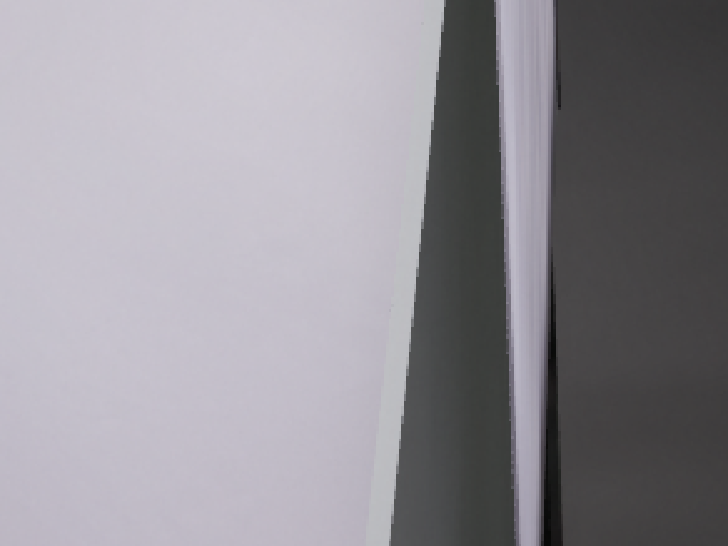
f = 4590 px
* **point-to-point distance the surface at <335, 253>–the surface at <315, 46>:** 0.16 m.
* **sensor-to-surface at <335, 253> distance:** 3.09 m.
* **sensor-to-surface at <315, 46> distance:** 3.01 m.
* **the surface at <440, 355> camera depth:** 2.27 m.
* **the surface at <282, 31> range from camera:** 3.01 m.
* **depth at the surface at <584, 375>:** 5.27 m.
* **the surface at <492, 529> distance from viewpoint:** 2.77 m.
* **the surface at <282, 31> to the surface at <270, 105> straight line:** 0.06 m.
